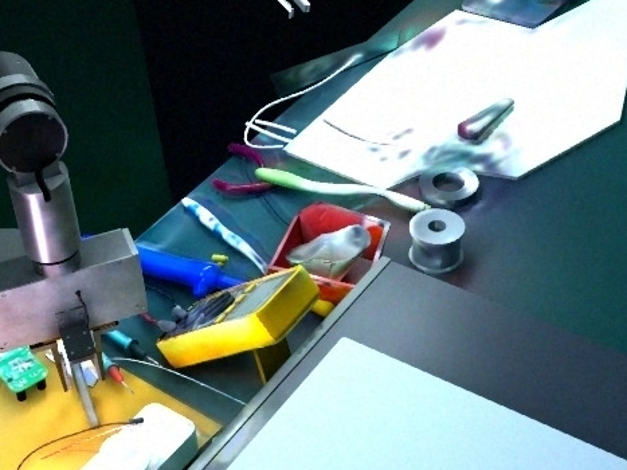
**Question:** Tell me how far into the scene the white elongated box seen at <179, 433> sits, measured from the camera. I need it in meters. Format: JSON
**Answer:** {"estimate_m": 1.13}

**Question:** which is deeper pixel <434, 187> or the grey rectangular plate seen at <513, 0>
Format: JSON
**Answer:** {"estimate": "grey rectangular plate seen at <513, 0>"}

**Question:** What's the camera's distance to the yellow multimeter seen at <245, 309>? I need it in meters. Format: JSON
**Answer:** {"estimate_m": 1.15}

